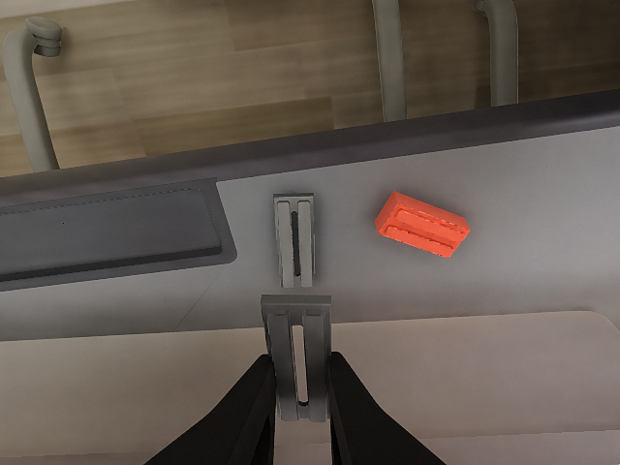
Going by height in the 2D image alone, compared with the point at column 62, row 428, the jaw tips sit higher.
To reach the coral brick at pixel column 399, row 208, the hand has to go right.
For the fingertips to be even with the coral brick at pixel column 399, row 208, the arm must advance 6.4 cm.
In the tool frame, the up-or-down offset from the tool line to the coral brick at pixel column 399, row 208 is 2.2 cm up.
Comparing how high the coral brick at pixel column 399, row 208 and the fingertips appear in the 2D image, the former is higher.
